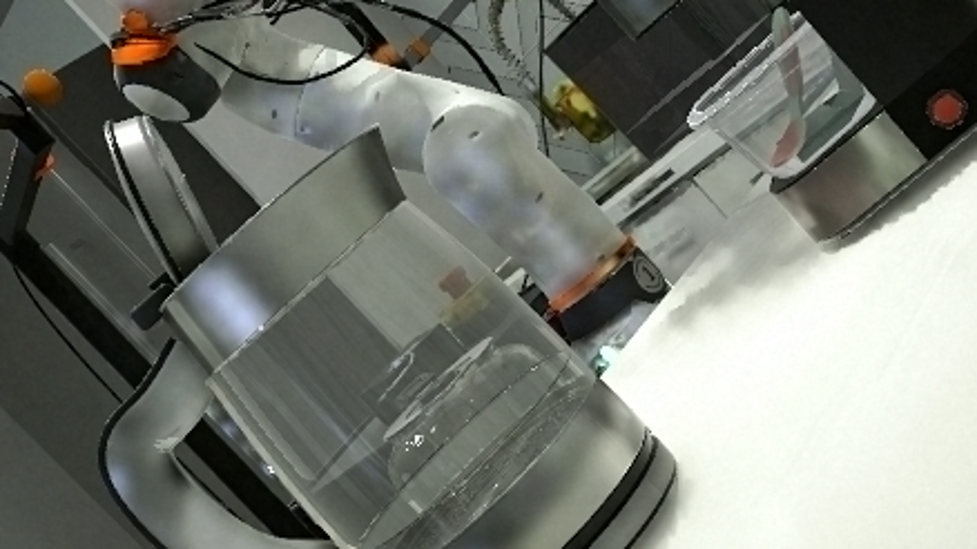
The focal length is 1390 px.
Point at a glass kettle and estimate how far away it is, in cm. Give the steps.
Position in the image: (451, 478)
Edge pixels: (134, 524), (454, 237)
Span in the image = √((454 − 134)² + (524 − 237)²) = 430 px
Physical span ≈ 20.4 cm
Depth = focal length × physical span / span in the image = 1390 × 20.4 / 430 = 65.9 cm
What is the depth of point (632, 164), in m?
2.814
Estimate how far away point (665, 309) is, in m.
1.099
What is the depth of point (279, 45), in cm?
148.9
